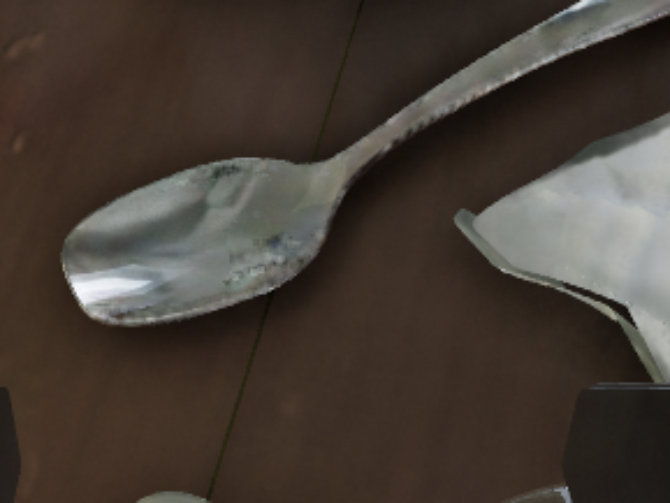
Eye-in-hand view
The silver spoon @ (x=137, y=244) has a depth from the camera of 0.261 m.
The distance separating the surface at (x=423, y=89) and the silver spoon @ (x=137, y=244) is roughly 0.078 m.
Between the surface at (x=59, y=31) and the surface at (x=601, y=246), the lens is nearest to the surface at (x=601, y=246).
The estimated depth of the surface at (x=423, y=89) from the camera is 0.277 m.
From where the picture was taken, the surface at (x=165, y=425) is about 0.251 m away.
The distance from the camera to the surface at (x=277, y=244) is 0.263 m.
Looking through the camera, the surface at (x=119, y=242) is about 0.260 m away.
